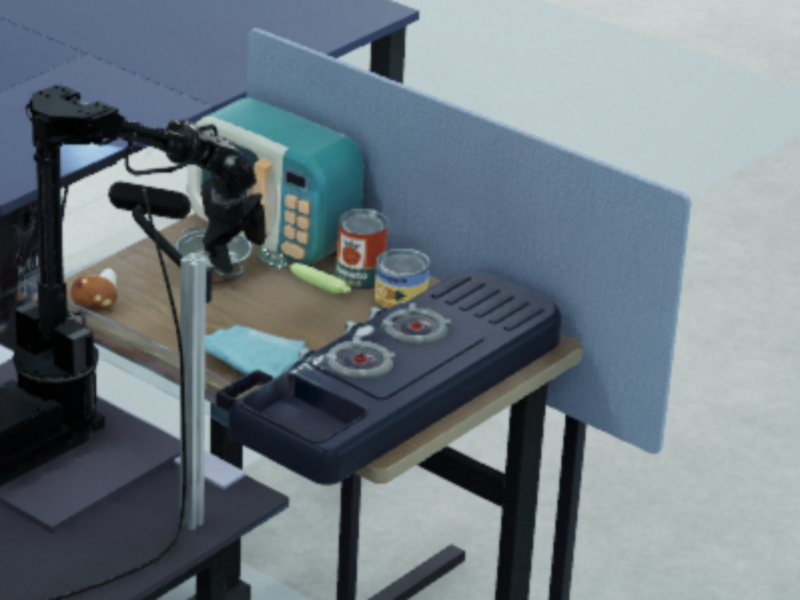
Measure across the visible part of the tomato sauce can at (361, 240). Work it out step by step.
Physical size ≈ 10.6 cm
Endpoints: (358, 288), (364, 208)
Size in the image = √((364 − 358)² + (288 − 208)²) = 80 px
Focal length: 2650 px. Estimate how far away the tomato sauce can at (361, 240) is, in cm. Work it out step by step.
Depth = focal length × physical size / size in the image = 2650 × 10.6 / 80 = 351.1 cm
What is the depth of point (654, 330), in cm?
326.7
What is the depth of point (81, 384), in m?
3.117
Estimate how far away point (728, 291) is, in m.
4.818
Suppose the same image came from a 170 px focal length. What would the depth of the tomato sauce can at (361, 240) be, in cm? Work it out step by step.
Depth = focal length × physical size / size in the image = 170 × 10.6 / 80 = 22.5 cm
